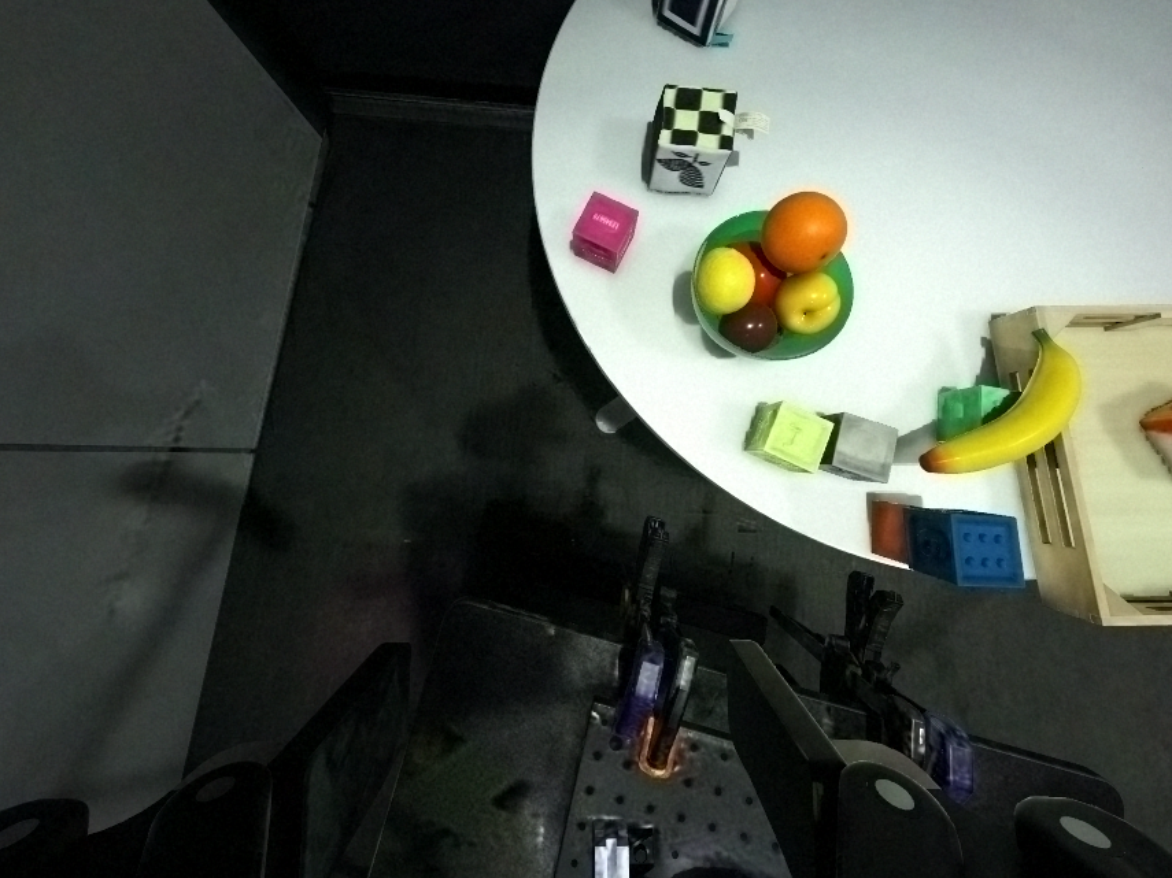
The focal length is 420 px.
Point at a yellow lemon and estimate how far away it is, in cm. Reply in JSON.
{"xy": [729, 270], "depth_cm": 37.1}
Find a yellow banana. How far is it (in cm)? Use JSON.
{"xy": [978, 452], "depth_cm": 37.5}
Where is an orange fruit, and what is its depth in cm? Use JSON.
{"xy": [801, 248], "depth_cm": 36.3}
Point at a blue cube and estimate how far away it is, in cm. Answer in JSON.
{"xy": [994, 545], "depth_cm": 33.8}
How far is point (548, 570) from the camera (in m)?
1.023
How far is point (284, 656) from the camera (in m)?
1.089
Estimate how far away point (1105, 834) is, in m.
0.048
